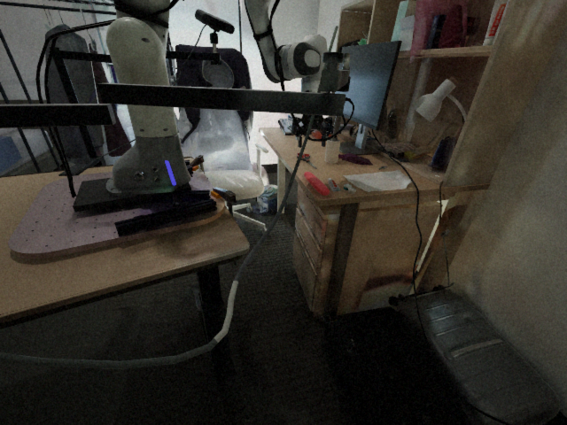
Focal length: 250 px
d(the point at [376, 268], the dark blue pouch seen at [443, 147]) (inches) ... 24.7
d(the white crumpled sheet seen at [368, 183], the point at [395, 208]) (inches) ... 6.9
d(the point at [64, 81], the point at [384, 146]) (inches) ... 55.7
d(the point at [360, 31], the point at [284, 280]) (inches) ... 69.3
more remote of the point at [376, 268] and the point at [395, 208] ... point at [376, 268]
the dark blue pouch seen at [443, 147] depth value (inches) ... 42.4
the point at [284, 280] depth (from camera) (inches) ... 62.6
